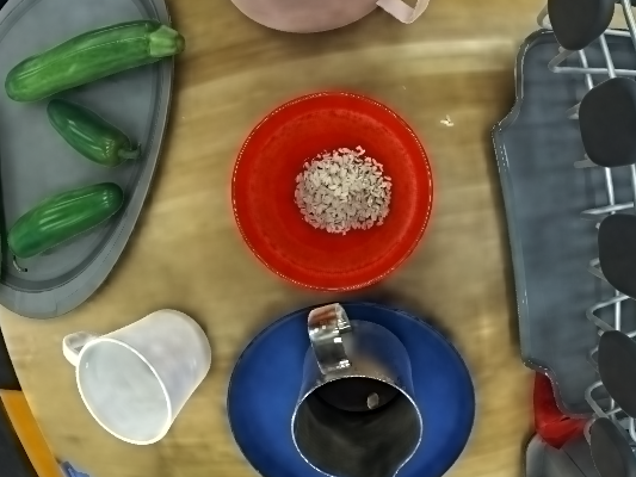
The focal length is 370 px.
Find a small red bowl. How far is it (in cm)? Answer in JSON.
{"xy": [273, 167], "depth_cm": 22.0}
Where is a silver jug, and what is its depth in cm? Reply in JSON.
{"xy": [368, 363], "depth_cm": 18.8}
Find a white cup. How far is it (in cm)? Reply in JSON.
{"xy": [136, 366], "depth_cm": 24.0}
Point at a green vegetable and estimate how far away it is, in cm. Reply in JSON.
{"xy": [35, 233], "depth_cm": 20.2}
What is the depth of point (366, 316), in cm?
25.5
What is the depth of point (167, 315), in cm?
23.6
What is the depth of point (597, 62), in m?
0.208
